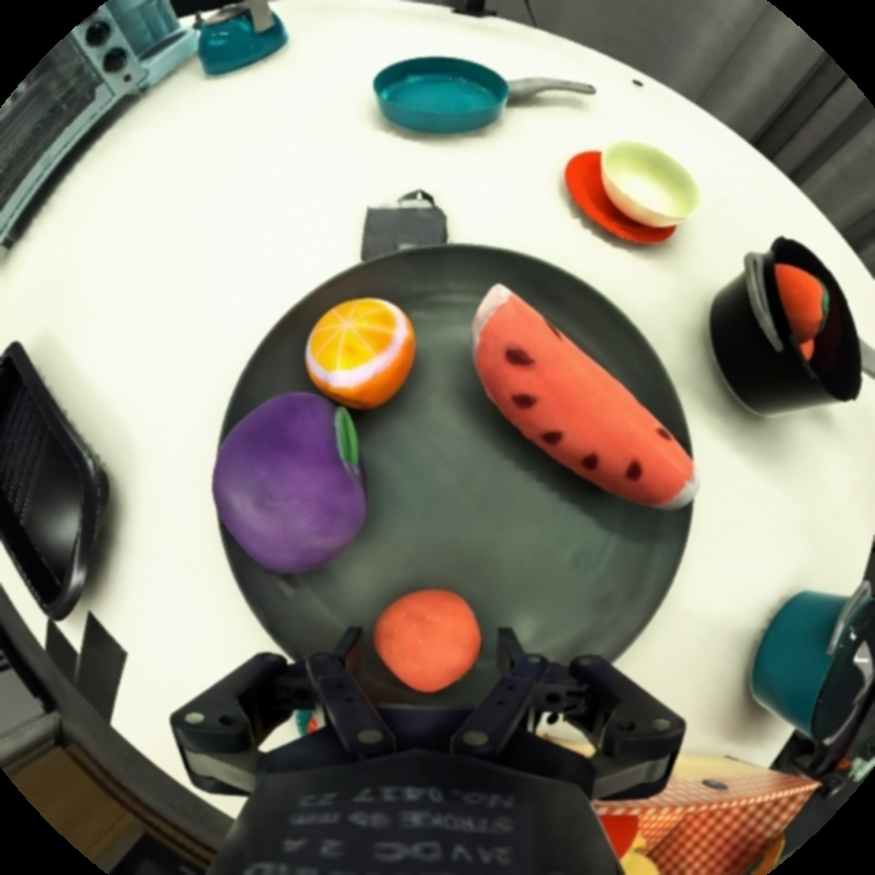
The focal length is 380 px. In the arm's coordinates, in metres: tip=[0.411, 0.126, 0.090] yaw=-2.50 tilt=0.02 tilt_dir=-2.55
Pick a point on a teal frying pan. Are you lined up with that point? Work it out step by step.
Teal frying pan: at (408, 82)
Where the gripper would land: (430, 628)
Error right in the image ≈ -0.023 m
Error up in the image ≈ 0.442 m
Image right, in the arm's axes = (cos(yaw), sin(yaw)) = (cos(-2.50), sin(-2.50)) = (-0.801, -0.598)
Image up, in the arm's axes = (-sin(yaw), cos(yaw)) = (0.598, -0.801)
Move = error right * image right + error up * image up = -0.023 * (-0.801, -0.598) + 0.442 * (0.598, -0.801) = (0.283, -0.340) m
Target = tip + move = (0.411, 0.126) + (0.283, -0.340) = (0.694, -0.214) m
Length of the move = sqrt(0.283^2 + (-0.340)^2) = 0.442 m
Lined up (within 0.02 m)? 0.442 >= 0.02, so no
